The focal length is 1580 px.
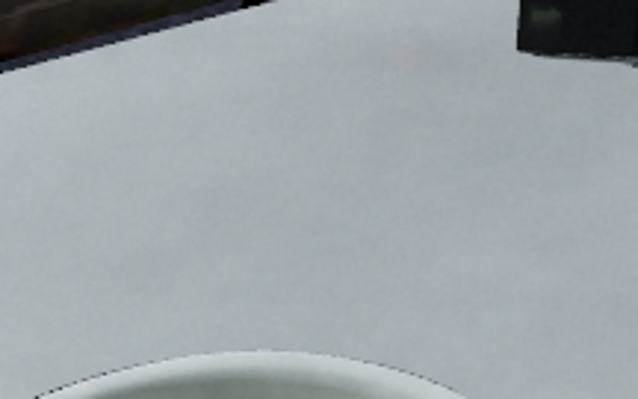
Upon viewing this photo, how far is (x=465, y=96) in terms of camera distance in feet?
1.823

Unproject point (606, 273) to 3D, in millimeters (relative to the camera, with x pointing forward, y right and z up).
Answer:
(455, 84, -22)

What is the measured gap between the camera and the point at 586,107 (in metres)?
0.539

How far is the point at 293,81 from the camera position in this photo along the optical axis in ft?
1.898

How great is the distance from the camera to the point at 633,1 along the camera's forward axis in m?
0.243

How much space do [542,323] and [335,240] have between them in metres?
0.077

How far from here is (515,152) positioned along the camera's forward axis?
0.519 metres

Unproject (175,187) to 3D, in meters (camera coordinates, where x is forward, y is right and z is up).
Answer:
(0.523, -0.046, 0.004)

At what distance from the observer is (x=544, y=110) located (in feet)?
1.773

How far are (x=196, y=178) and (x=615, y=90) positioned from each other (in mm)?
149

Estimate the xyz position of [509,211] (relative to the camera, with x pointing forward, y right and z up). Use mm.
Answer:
(489, 59, -4)

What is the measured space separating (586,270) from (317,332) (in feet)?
0.265

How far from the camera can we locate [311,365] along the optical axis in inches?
13.65

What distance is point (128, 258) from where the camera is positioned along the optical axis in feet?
1.607

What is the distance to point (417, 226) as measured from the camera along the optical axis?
48.7 centimetres
